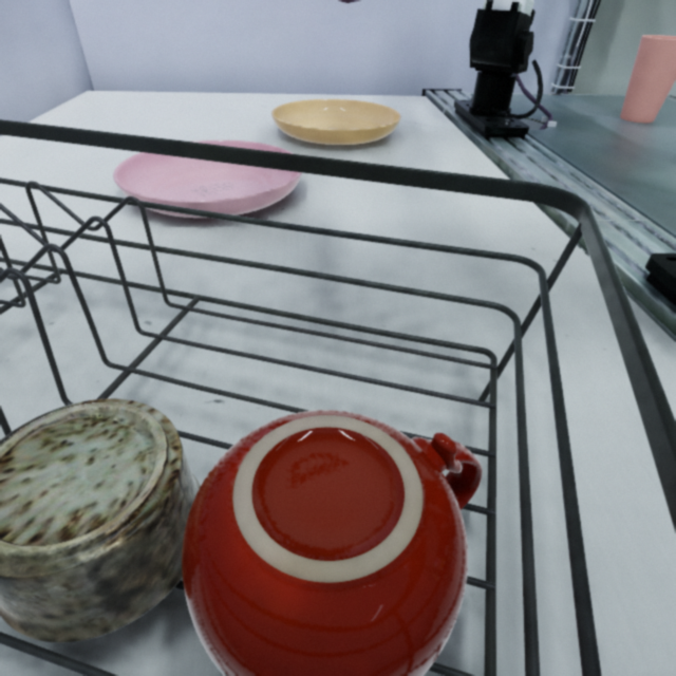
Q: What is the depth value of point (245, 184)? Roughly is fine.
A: 0.52 metres.
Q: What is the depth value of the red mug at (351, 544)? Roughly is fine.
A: 0.11 metres.
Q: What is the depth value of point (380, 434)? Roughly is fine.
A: 0.14 metres.
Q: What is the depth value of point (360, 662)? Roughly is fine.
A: 0.10 metres.
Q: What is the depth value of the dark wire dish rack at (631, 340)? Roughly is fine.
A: 0.13 metres.
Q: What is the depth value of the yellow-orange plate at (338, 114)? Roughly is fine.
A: 0.78 metres.
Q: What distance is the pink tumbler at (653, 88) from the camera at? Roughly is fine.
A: 0.77 metres.
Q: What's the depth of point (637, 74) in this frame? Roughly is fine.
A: 0.78 metres.
